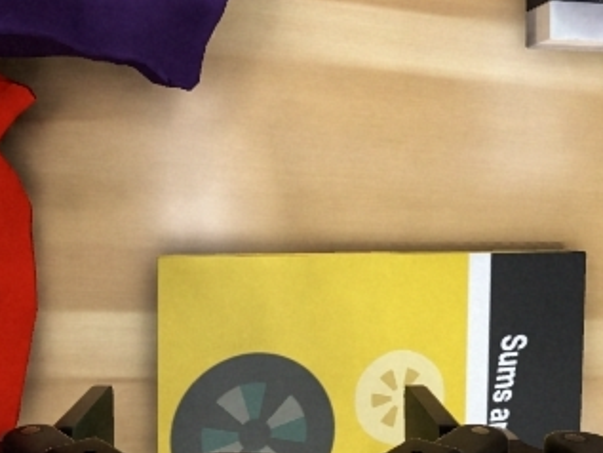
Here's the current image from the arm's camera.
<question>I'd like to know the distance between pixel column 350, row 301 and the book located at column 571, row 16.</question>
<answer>approx. 15.2 centimeters</answer>
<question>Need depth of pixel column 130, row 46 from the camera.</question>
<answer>approx. 17.8 centimeters</answer>
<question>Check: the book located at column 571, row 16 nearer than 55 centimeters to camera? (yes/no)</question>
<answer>yes</answer>
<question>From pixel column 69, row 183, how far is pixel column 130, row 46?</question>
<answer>approx. 7.8 centimeters</answer>
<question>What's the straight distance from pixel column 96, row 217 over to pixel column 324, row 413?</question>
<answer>approx. 12.0 centimeters</answer>
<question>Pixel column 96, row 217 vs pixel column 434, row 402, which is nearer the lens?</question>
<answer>pixel column 434, row 402</answer>
